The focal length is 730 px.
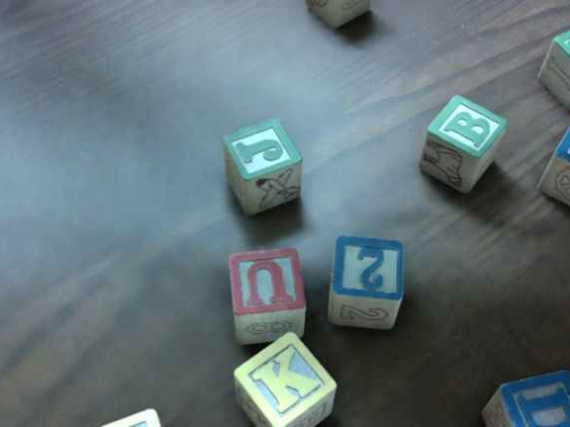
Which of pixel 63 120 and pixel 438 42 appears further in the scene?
pixel 438 42

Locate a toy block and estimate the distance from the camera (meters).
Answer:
[368,259], 0.320 meters

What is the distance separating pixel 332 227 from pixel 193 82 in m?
0.123

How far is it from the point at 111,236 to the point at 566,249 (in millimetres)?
222

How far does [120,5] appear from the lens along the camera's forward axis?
0.451 meters

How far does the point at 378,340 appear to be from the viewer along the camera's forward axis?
1.085 feet

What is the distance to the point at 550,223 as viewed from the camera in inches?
14.43

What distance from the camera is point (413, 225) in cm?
36.5

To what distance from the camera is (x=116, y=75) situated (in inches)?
16.49

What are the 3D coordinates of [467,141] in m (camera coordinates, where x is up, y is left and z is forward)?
(0.035, -0.089, 0.357)

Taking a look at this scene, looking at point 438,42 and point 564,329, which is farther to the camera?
point 438,42

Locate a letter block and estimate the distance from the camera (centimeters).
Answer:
[466,153], 35.3 centimeters

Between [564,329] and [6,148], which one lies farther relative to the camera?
[6,148]

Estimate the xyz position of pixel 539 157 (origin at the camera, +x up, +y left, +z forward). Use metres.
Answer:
(0.030, -0.135, 0.390)

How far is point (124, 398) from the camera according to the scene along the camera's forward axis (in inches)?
12.37

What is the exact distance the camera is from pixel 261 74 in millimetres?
421

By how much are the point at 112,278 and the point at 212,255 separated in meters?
0.048

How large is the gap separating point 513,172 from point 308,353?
0.532 ft

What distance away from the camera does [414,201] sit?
373mm
